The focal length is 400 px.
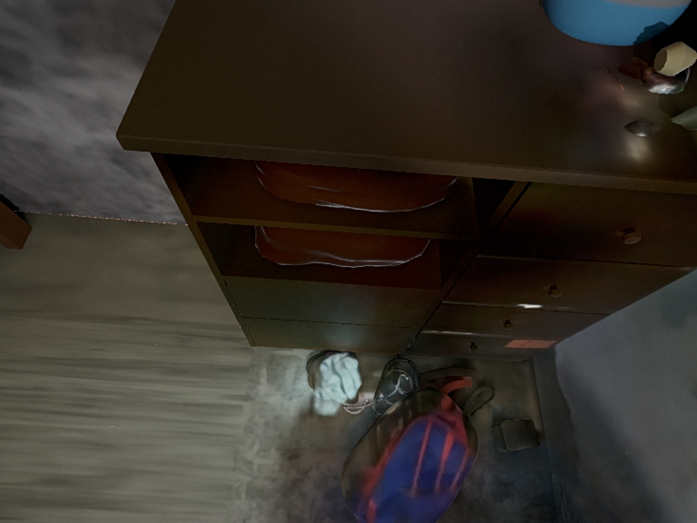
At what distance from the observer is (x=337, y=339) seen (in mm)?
1279

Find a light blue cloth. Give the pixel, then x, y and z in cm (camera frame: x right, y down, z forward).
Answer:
(346,378), at (-0.7, 38.3, 130.7)

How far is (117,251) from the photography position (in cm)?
153.2

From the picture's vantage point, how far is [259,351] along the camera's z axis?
1388 mm

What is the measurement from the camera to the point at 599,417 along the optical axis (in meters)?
1.07

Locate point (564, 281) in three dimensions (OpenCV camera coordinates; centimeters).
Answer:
(45.0, 4.1, 82.9)

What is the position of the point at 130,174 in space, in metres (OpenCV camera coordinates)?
(-0.739, -0.294, 1.347)

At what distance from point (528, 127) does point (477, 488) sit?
44.65 inches

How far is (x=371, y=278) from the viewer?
2.983 feet

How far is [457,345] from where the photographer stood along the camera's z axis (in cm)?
126.3

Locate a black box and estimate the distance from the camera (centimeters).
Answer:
(505, 433), 123.4 centimeters

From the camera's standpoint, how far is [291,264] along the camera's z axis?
0.90m

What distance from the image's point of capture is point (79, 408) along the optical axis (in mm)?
1268

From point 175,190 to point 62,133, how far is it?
2.841 feet

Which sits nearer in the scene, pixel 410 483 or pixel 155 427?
pixel 410 483

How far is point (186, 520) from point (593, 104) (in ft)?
4.58

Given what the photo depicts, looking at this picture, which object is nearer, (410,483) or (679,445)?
(679,445)

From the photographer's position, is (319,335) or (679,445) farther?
(319,335)

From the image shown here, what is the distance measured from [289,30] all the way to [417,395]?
103.4 cm
